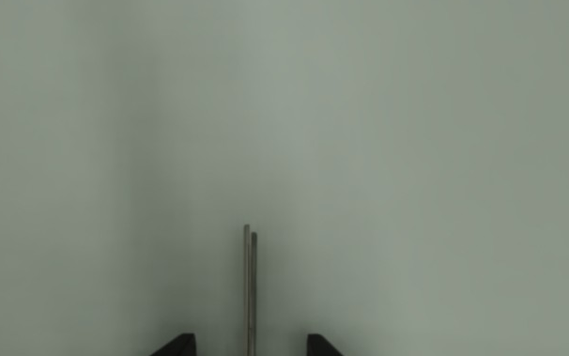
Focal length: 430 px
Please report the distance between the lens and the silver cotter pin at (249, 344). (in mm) About 102 mm
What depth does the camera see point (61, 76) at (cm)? About 11.5 cm
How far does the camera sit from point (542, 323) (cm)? About 10.6 cm
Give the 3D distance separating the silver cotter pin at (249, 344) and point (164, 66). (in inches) About 3.0 in
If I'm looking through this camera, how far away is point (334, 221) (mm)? About 109 mm
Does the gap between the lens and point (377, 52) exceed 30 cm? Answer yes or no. No
